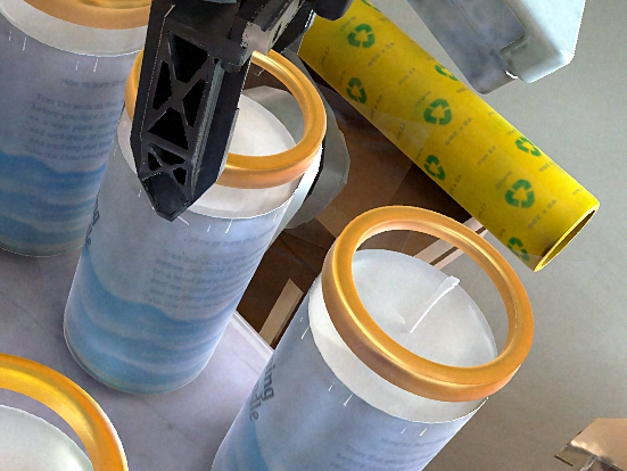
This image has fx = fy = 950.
The candle jar seen at x=399, y=440 has a depth from the camera of 296 mm.
Behind pixel x=192, y=19, at a greater camera distance, sits pixel x=450, y=355, by 77 mm.
From the viewpoint of this photo, pixel x=254, y=7 is 231 mm away.
The camera sees pixel x=269, y=46 at a depth of 231 mm.
Pixel x=461, y=92 lies at roughly 962 mm from the camera.
A straight line from pixel x=461, y=92 to the candle jar seen at x=399, y=440 would be 710 mm long.
The camera sees pixel x=264, y=449 at a depth of 332 mm.
Along the camera's viewing axis, pixel x=357, y=431 is 296 mm out.
